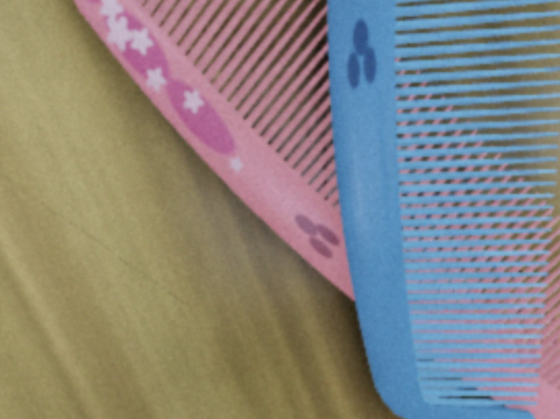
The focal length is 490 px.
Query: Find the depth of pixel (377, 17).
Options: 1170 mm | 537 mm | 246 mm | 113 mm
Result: 113 mm
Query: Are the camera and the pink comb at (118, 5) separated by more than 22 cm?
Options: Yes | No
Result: No
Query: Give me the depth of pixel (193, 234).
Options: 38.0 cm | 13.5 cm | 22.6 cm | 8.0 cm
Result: 13.5 cm
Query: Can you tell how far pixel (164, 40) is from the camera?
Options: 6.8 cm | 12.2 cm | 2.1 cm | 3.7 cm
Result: 12.2 cm
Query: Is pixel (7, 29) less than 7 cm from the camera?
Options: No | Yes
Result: No
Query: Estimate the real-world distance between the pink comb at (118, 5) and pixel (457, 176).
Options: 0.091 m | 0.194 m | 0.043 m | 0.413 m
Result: 0.091 m
